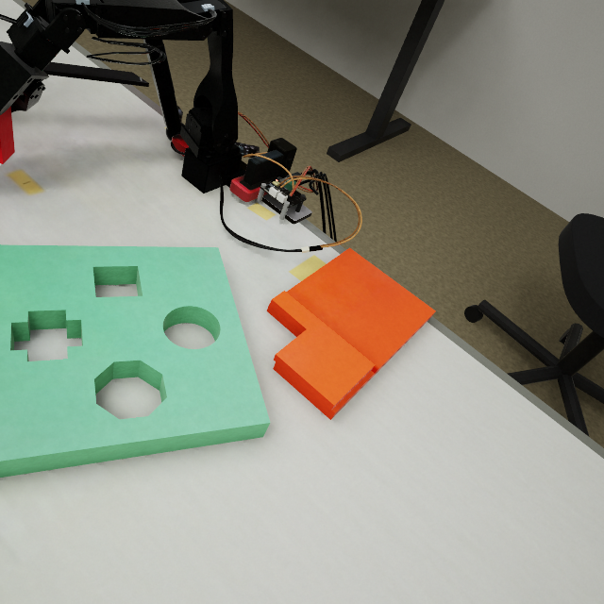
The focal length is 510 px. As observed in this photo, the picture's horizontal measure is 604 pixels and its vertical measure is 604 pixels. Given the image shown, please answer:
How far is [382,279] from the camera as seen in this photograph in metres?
0.50

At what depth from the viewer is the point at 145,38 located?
1.274 feet

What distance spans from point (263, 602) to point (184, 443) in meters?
0.10

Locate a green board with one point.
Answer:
(115, 346)

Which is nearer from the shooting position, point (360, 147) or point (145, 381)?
point (145, 381)

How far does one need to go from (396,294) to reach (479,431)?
145 millimetres

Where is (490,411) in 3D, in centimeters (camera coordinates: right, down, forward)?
(16.3, 9.5, 43.9)

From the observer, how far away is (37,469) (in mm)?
295

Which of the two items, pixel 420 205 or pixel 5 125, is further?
pixel 420 205

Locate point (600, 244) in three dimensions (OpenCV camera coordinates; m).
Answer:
(0.756, -0.145, 1.282)

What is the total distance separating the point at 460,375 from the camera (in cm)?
45.8

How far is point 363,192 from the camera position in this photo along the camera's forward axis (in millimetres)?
2046

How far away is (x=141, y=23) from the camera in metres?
0.38

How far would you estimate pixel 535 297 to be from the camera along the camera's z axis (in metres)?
1.91

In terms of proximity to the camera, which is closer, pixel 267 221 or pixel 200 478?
pixel 200 478

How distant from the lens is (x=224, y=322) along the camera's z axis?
38.8 centimetres

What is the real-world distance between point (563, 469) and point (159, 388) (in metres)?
0.33

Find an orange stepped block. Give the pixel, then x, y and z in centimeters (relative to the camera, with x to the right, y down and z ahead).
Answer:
(331, 343), at (2.4, 3.4, 41.1)

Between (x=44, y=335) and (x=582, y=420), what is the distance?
1413 mm
